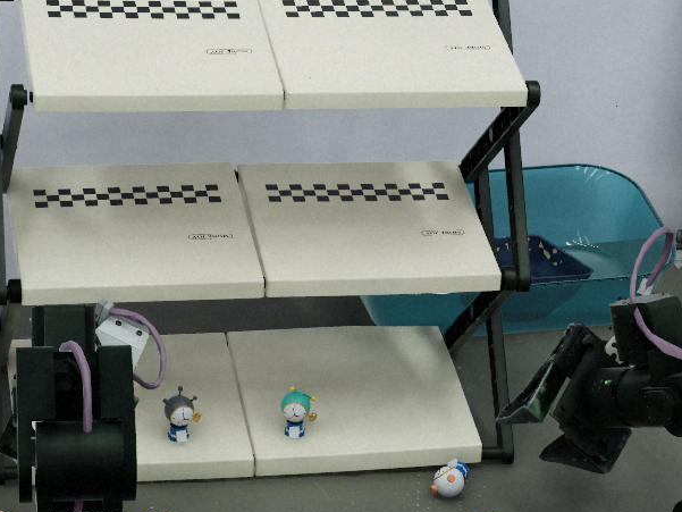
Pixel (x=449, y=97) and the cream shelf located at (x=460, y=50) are 0.09 metres apart.
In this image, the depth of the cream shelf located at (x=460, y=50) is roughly 2.83 metres.
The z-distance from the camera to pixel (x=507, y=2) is 2.95 metres.
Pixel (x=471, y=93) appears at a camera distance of 2.76 metres.
